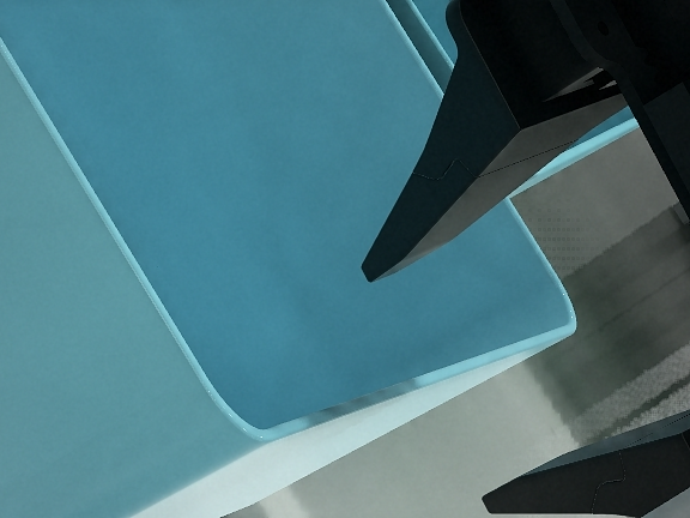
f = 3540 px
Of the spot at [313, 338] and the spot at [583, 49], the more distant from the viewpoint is the spot at [313, 338].
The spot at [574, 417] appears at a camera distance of 113.5 centimeters.
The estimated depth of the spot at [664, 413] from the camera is 122.5 centimeters.
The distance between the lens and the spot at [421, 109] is 85.7 centimeters.
